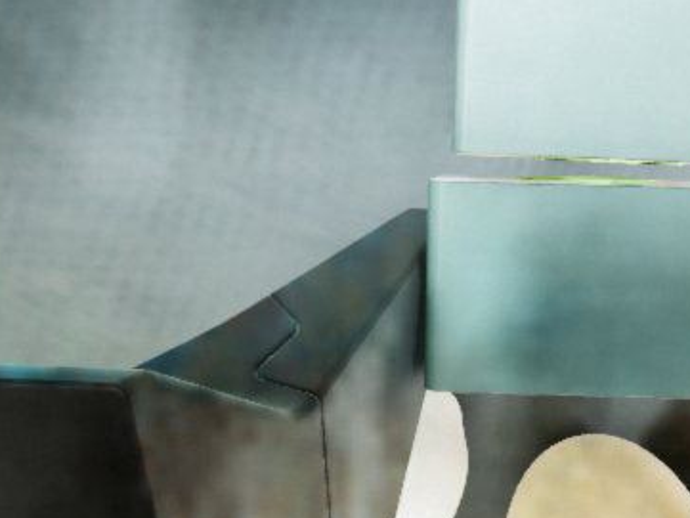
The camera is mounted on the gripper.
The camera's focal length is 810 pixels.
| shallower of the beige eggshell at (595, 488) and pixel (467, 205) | Pixel (467, 205). |
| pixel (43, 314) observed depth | 18.5 centimeters. |
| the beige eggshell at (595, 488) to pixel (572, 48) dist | 9.2 centimeters. |
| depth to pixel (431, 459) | 14.6 centimeters. |
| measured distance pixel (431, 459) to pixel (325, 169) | 6.4 centimeters. |
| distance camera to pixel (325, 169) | 17.1 centimeters. |
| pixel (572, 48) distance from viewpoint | 7.6 centimeters. |
